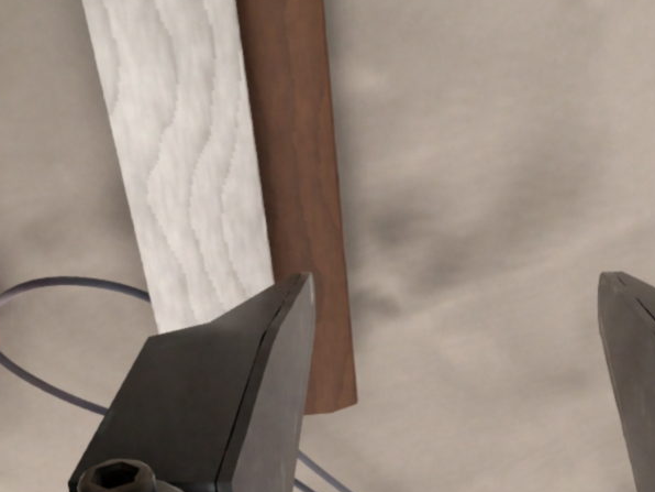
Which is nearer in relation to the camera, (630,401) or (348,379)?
(630,401)

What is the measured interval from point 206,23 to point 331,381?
8.2 centimetres

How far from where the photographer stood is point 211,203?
17.3cm

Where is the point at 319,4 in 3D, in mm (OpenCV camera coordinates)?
(-1, -36, 167)

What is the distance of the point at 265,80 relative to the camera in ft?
0.565

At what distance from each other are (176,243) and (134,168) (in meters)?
0.015

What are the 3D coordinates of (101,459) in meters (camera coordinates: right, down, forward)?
(-0.017, 0.017, 0.085)

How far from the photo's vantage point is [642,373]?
0.108 metres

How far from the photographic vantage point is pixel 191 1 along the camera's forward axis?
6.04 inches

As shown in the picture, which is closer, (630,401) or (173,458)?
(173,458)

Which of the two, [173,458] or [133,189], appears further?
[133,189]

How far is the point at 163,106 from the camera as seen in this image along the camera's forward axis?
16.3 centimetres

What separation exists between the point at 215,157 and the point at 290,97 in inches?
0.63

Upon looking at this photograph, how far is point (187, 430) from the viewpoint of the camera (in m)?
0.088

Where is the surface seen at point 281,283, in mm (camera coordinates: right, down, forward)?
(-5, 4, 130)

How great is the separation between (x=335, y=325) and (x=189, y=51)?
6.6 centimetres

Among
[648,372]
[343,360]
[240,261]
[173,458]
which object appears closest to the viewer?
[173,458]

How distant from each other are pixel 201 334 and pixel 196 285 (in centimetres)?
7.7

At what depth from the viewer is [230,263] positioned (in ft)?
0.592

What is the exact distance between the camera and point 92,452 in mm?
86

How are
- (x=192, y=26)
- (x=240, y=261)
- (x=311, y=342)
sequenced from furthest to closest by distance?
(x=240, y=261) → (x=192, y=26) → (x=311, y=342)

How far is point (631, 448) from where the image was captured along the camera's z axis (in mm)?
115
